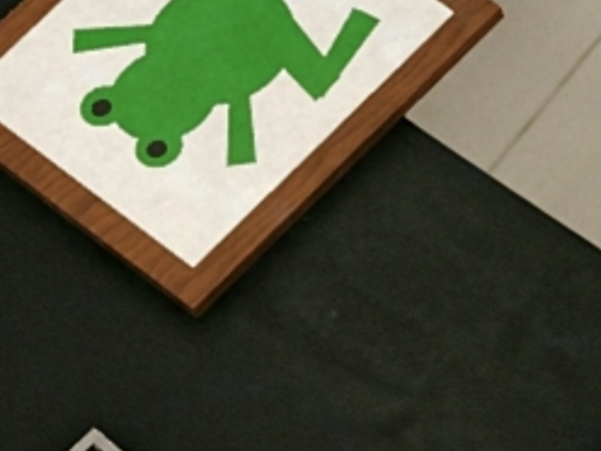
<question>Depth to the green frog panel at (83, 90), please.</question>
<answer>1.61 metres</answer>
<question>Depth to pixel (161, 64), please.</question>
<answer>1.61 metres</answer>
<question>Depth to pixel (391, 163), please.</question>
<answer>1.58 metres</answer>
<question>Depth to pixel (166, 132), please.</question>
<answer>1.59 metres</answer>
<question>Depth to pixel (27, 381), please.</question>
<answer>1.56 metres</answer>
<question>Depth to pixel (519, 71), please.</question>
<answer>2.50 metres</answer>
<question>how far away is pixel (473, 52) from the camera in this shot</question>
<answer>2.52 metres</answer>
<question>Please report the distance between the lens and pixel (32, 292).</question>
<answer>1.58 metres</answer>
